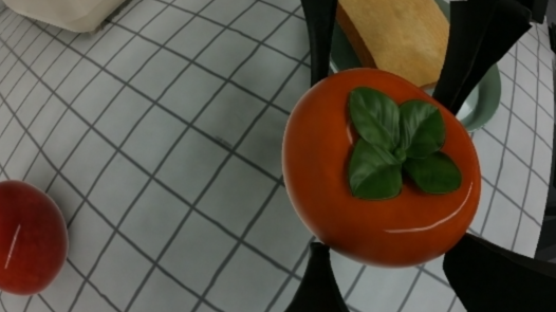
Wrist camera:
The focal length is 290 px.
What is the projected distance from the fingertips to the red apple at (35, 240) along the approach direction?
8 mm
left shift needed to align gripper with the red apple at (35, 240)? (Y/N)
Y
